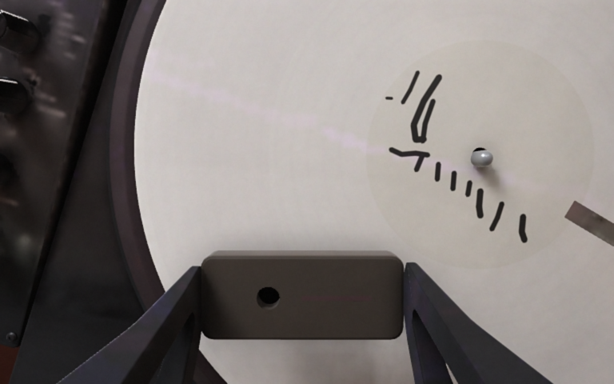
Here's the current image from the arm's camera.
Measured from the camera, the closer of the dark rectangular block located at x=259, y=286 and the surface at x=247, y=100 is the dark rectangular block located at x=259, y=286.
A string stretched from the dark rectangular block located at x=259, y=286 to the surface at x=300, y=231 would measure 4.3 centimeters.
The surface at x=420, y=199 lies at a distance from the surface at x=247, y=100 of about 8.6 centimeters.
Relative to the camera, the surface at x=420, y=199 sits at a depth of 16.8 centimeters.
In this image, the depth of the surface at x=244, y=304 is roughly 13.1 centimeters.
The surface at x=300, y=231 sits 16.9 centimeters from the camera.
